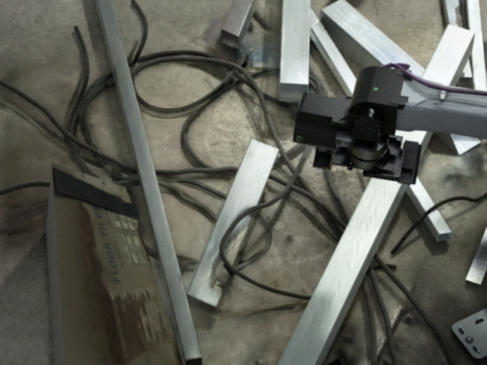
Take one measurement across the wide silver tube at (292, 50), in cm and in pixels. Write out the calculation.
Actual size ≈ 4.8 cm
Edge pixels: (281, 50), (309, 51)
Apparent size = √((309 − 281)² + (51 − 50)²) = 28 px
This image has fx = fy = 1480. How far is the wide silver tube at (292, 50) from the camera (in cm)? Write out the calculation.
Distance from the camera = focal length × actual size / apparent size = 1480 × 4.8 / 28 = 253.7 cm
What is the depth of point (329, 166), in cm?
210.4
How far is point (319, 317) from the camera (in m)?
2.15
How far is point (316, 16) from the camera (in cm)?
262.3
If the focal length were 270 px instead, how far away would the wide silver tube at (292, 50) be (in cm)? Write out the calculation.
Distance from the camera = focal length × actual size / apparent size = 270 × 4.8 / 28 = 46.3 cm
